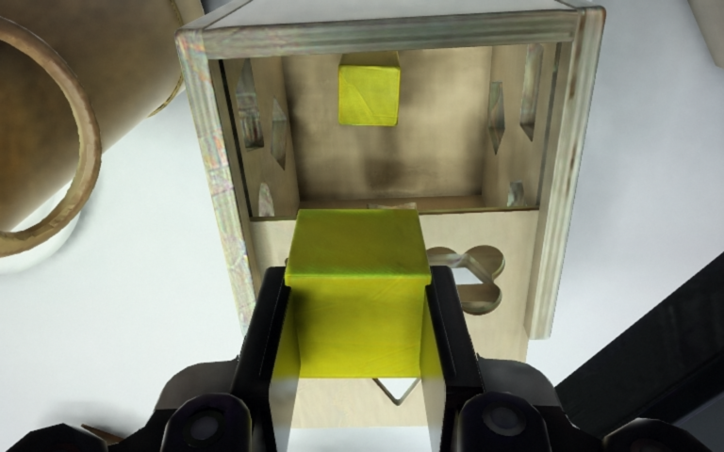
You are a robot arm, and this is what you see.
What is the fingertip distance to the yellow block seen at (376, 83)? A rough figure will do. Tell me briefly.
The yellow block seen at (376, 83) is 0.15m away.
